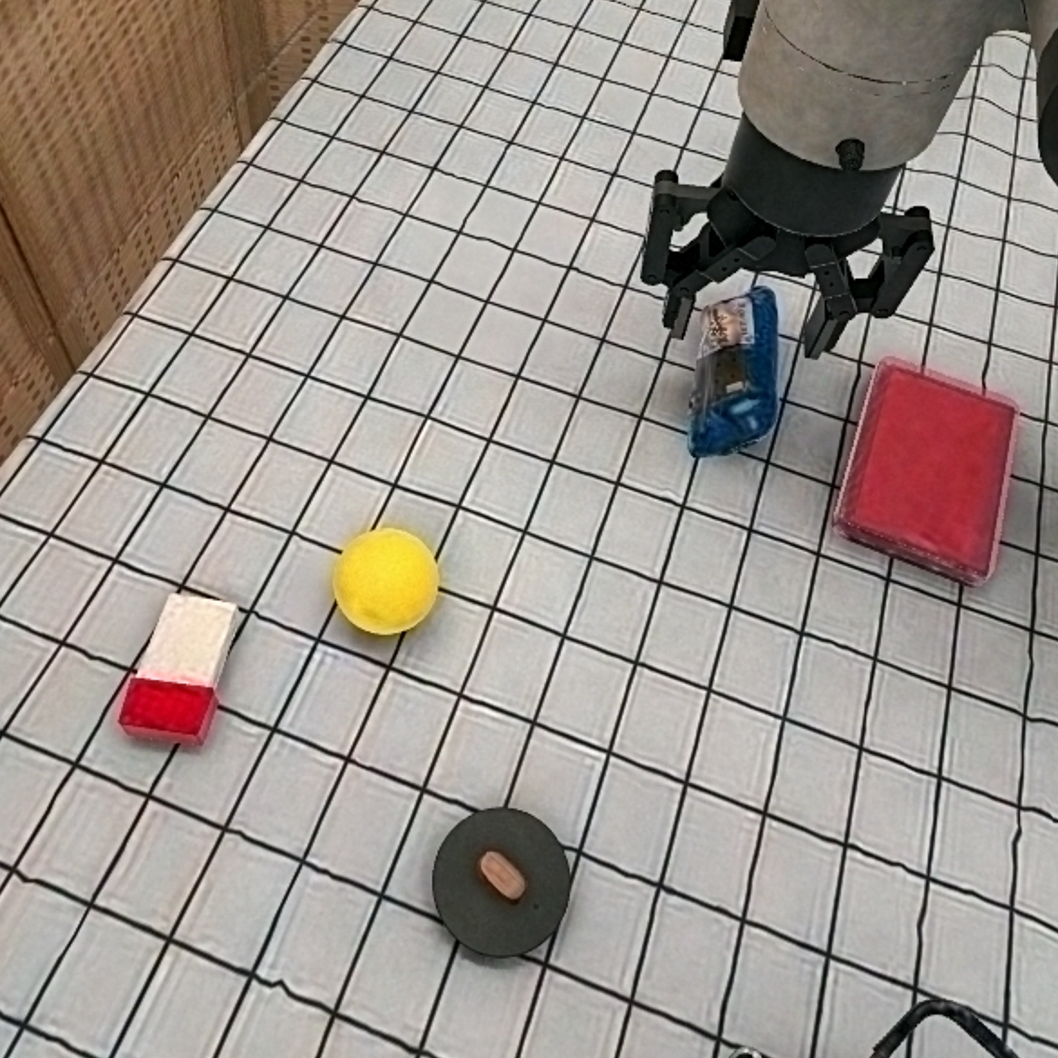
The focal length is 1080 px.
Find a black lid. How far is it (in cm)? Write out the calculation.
Pixel: (514, 903)
Endpoints: (432, 882), (571, 882)
Apparent size = 571 - 432 = 139 px
Real size ~ 6.0 cm
Depth = focal length * real size / apparent size = 1080 * 6.0 / 139 = 46.6 cm
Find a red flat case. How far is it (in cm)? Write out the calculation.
Pixel: (944, 431)
Endpoints: (850, 449), (1007, 492)
Apparent size = sqrt((1007 - 850)**2 + (492 - 449)**2) = 163 px
Real size ~ 8.7 cm
Depth = focal length * real size / apparent size = 1080 * 8.7 / 163 = 57.6 cm
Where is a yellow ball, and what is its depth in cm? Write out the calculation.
Pixel: (396, 590)
Endpoints: (349, 544), (423, 618)
Apparent size = sqrt((423 - 349)**2 + (618 - 544)**2) = 105 px
Real size ~ 5.0 cm
Depth = focal length * real size / apparent size = 1080 * 5.0 / 105 = 51.4 cm
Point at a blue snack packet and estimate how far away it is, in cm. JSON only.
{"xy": [744, 400], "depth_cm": 59.9}
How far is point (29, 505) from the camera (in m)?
0.570
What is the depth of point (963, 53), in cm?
41.0
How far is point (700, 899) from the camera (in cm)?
48.0
